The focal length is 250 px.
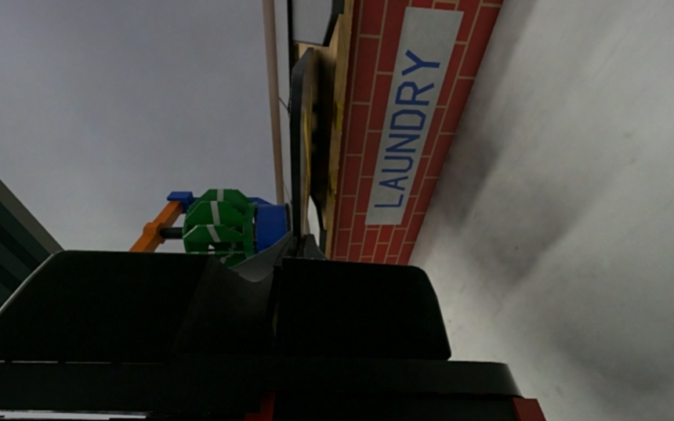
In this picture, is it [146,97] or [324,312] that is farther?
[146,97]

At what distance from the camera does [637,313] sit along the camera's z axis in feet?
0.326

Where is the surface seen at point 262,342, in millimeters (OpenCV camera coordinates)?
(-23, 41, 73)

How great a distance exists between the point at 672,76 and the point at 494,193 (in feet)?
0.281

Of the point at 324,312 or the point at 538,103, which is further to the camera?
the point at 538,103

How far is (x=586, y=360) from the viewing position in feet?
0.378

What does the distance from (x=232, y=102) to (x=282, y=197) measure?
33.0 cm

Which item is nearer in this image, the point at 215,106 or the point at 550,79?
the point at 550,79

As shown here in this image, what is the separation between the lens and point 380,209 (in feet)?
0.802

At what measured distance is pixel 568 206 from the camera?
0.125 m

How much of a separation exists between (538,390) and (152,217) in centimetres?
93.2

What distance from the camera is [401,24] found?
0.535 ft

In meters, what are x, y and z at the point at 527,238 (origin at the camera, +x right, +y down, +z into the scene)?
(0.107, 0.016, 0.146)

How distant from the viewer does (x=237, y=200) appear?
0.266 metres

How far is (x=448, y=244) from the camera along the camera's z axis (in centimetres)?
21.9

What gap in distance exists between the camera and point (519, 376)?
14.8 centimetres

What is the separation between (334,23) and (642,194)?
0.535ft

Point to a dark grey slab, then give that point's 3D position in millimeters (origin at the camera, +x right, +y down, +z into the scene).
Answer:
(300, 106), at (-15, -40, 97)
